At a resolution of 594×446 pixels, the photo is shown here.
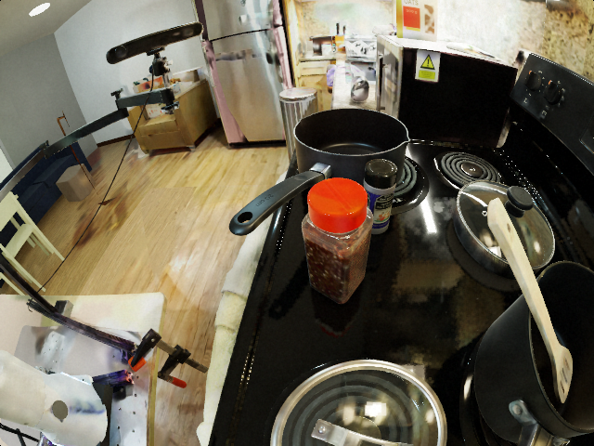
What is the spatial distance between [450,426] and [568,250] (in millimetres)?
389

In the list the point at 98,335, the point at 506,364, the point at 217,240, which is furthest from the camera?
the point at 217,240

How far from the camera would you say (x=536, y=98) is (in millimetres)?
329

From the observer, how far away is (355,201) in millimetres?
220

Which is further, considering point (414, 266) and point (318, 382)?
point (414, 266)

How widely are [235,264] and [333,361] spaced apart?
0.843 ft

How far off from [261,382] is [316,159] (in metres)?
0.316

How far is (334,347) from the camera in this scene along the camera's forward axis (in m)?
0.268

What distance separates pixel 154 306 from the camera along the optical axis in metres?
0.523

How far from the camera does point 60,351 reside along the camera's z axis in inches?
15.90

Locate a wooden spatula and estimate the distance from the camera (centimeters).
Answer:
(525, 282), 12.8 centimeters

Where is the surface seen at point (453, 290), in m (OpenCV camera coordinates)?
(0.212, 0.091, 0.293)

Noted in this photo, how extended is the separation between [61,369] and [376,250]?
0.783 metres

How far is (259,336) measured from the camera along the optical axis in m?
0.287

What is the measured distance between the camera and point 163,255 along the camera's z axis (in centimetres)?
162.1

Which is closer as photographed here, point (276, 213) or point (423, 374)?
point (423, 374)

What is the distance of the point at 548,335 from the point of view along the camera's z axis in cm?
13.1

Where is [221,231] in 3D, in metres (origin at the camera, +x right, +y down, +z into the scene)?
(-0.527, 0.061, 1.726)
